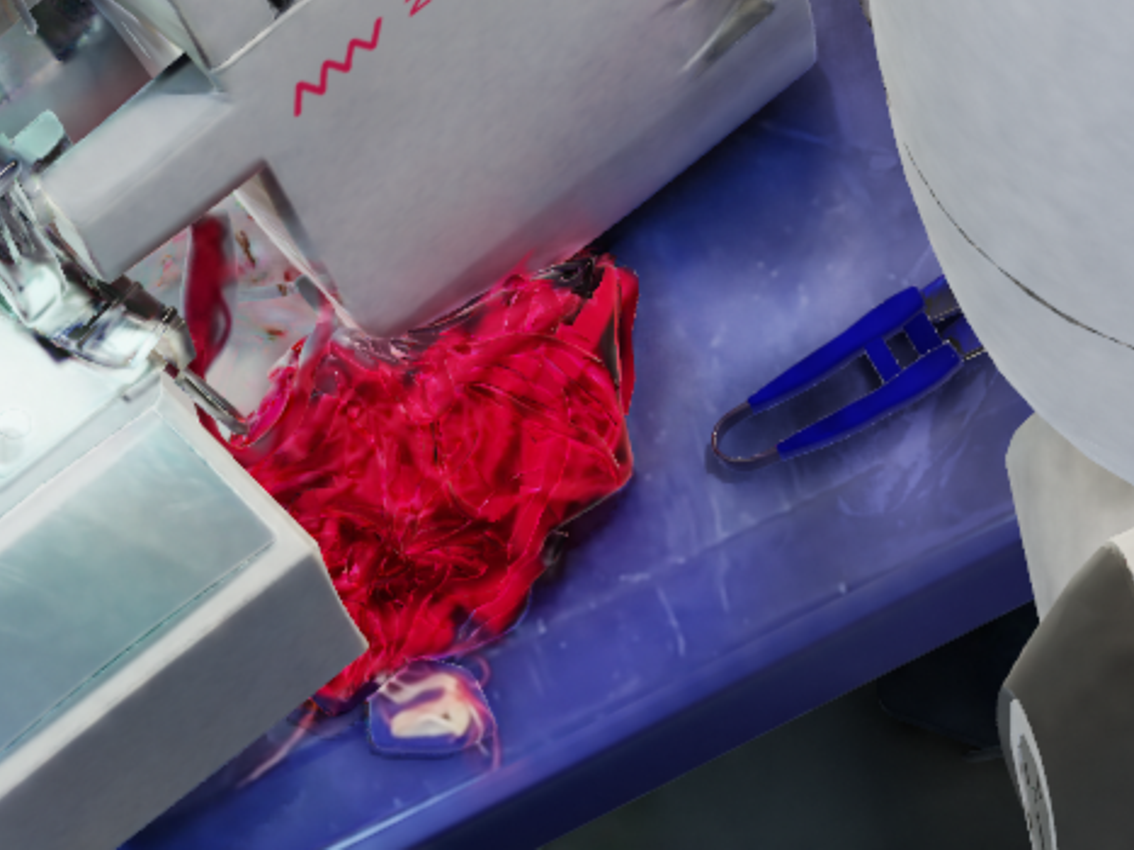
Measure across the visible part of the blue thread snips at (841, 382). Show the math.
Physical size ≈ 2.2 cm
Opposite edges: (818, 348), (869, 424)
Size in the image = √((869 − 818)² + (424 − 348)²) = 92 px
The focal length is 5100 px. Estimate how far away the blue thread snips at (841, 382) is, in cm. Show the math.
Distance from the camera = focal length × physical size / size in the image = 5100 × 2.2 / 92 = 122.0 cm
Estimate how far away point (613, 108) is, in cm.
113.7
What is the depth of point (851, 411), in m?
1.16
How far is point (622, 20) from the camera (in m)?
1.12
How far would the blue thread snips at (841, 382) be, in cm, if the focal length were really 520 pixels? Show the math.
Distance from the camera = focal length × physical size / size in the image = 520 × 2.2 / 92 = 12.4 cm
